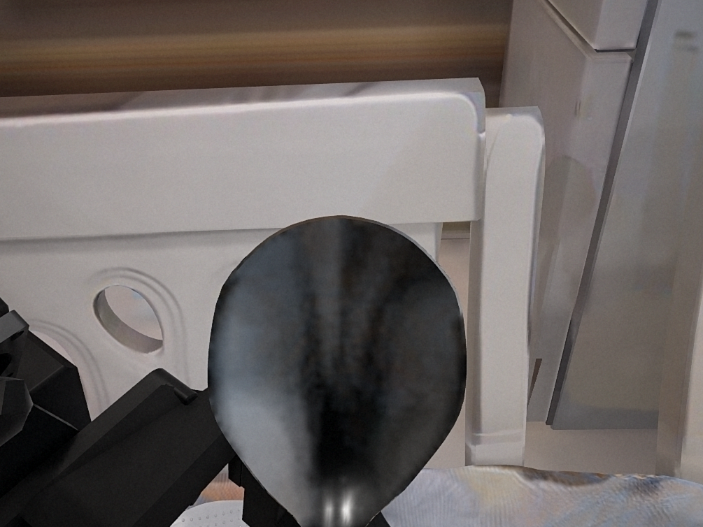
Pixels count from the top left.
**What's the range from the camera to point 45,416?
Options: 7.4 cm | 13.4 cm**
13.4 cm

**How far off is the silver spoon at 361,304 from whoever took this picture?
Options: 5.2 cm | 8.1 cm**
8.1 cm

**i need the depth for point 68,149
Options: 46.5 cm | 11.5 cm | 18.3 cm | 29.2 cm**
29.2 cm

